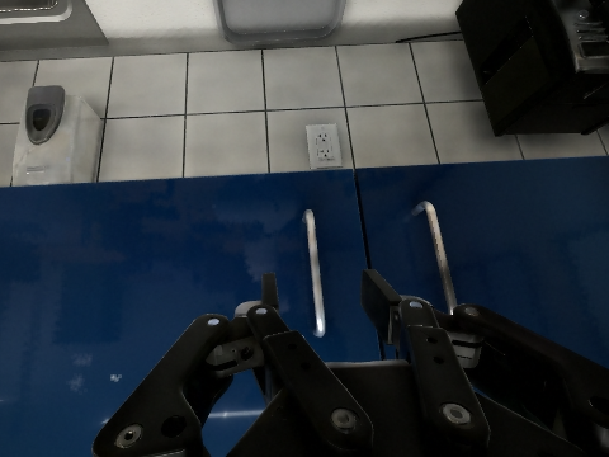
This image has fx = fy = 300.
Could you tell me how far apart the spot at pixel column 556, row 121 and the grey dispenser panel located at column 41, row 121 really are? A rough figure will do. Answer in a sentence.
The spot at pixel column 556, row 121 and the grey dispenser panel located at column 41, row 121 are 1.06 m apart.
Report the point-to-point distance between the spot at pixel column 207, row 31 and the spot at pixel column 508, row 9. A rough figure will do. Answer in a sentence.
The 3D distance between the spot at pixel column 207, row 31 and the spot at pixel column 508, row 9 comes to 0.66 m.
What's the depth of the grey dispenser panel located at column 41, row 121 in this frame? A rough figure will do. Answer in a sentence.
The camera sees the grey dispenser panel located at column 41, row 121 at a depth of 0.57 m.
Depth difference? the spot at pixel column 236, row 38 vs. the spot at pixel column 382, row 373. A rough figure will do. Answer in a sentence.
The range offset of the spot at pixel column 236, row 38 beyond the spot at pixel column 382, row 373 is 0.67 m.
